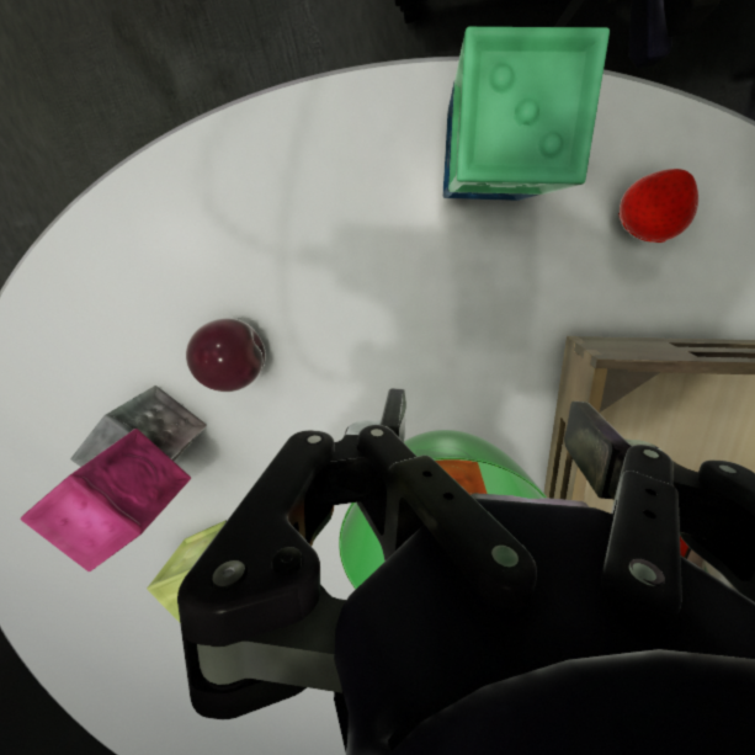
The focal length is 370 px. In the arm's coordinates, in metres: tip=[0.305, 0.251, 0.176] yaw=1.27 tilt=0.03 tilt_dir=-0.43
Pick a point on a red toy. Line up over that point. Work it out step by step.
Red toy: pixel (650, 213)
Going straight down, the gripper lands at: (457, 332)
Offset right in the picture: about 0.102 m
Offset up in the picture: about 0.092 m
Picture right, in the arm's axes = (cos(yaw), sin(yaw)) = (cos(1.27), sin(1.27)) = (0.296, 0.955)
Picture up, in the arm's axes = (-sin(yaw), cos(yaw)) = (-0.955, 0.296)
Move = offset right * picture right + offset up * picture up = 0.102 * (0.296, 0.955) + 0.092 * (-0.955, 0.296) = (-0.058, 0.125) m
Goal = tip + move = (0.305, 0.251) + (-0.058, 0.125) = (0.247, 0.376) m
Distance to move = sqrt((-0.058)^2 + 0.125^2) = 0.138 m
Lined up to begin with (within 0.02 m)? 0.138 >= 0.02, so no
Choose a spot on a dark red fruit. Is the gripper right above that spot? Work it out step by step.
Dark red fruit: pixel (234, 350)
Going straight down, the gripper lands at: (457, 332)
Offset right in the picture: about -0.156 m
Offset up in the picture: about -0.012 m
Picture right, in the arm's axes = (cos(yaw), sin(yaw)) = (cos(1.27), sin(1.27)) = (0.296, 0.955)
Picture up, in the arm's axes = (-sin(yaw), cos(yaw)) = (-0.955, 0.296)
Move = offset right * picture right + offset up * picture up = -0.156 * (0.296, 0.955) + (-0.012) * (-0.955, 0.296) = (-0.035, -0.153) m
Goal = tip + move = (0.305, 0.251) + (-0.035, -0.153) = (0.270, 0.098) m
Distance to move = sqrt((-0.035)^2 + (-0.153)^2) = 0.157 m
Lined up (within 0.02 m)? 0.157 >= 0.02, so no
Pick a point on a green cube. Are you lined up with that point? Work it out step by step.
Green cube: pixel (552, 80)
Going straight down, the gripper lands at: (457, 332)
Offset right in the picture: about 0.015 m
Offset up in the picture: about 0.134 m
Picture right, in the arm's axes = (cos(yaw), sin(yaw)) = (cos(1.27), sin(1.27)) = (0.296, 0.955)
Picture up, in the arm's axes = (-sin(yaw), cos(yaw)) = (-0.955, 0.296)
Move = offset right * picture right + offset up * picture up = 0.015 * (0.296, 0.955) + 0.134 * (-0.955, 0.296) = (-0.124, 0.054) m
Goal = tip + move = (0.305, 0.251) + (-0.124, 0.054) = (0.181, 0.305) m
Distance to move = sqrt((-0.124)^2 + 0.054^2) = 0.135 m
Lined up (within 0.02 m)? 0.135 >= 0.02, so no
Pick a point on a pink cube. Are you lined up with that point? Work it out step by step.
Pink cube: pixel (85, 515)
Going straight down, the gripper lands at: (457, 332)
Offset right in the picture: about -0.227 m
Offset up in the picture: about -0.103 m
Picture right, in the arm's axes = (cos(yaw), sin(yaw)) = (cos(1.27), sin(1.27)) = (0.296, 0.955)
Picture up, in the arm's axes = (-sin(yaw), cos(yaw)) = (-0.955, 0.296)
Move = offset right * picture right + offset up * picture up = -0.227 * (0.296, 0.955) + (-0.103) * (-0.955, 0.296) = (0.031, -0.247) m
Goal = tip + move = (0.305, 0.251) + (0.031, -0.247) = (0.336, 0.004) m
Distance to move = sqrt(0.031^2 + (-0.247)^2) = 0.249 m
Lined up (within 0.02 m)? 0.249 >= 0.02, so no
